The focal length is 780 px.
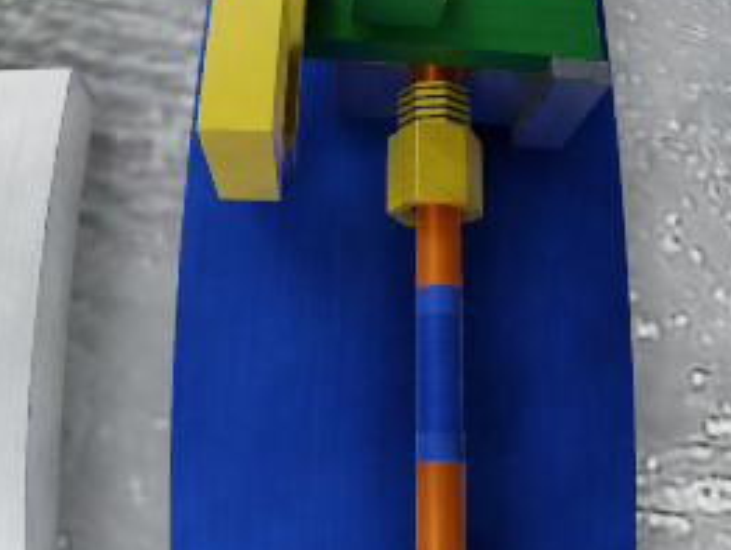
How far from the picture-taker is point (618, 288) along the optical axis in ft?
0.520

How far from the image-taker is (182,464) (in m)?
0.144

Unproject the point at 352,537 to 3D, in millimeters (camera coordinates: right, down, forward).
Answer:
(-3, 50, 143)

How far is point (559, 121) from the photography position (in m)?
0.152

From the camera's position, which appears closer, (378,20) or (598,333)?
(378,20)

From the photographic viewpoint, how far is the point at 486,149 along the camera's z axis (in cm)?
16.4

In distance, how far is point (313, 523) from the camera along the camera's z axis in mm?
143

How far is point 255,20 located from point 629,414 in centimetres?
10.7

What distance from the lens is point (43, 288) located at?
0.507 ft

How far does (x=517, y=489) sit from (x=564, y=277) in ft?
0.148

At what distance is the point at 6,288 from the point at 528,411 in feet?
0.363

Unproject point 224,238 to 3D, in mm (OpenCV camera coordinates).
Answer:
(-29, -7, 156)

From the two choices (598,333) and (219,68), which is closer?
(219,68)

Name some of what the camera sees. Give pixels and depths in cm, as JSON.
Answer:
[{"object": "nut", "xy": [442, 174], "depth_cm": 13.3}]

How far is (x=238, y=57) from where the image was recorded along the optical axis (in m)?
0.101

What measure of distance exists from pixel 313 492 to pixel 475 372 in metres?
0.040

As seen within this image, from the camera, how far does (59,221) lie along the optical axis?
164 millimetres
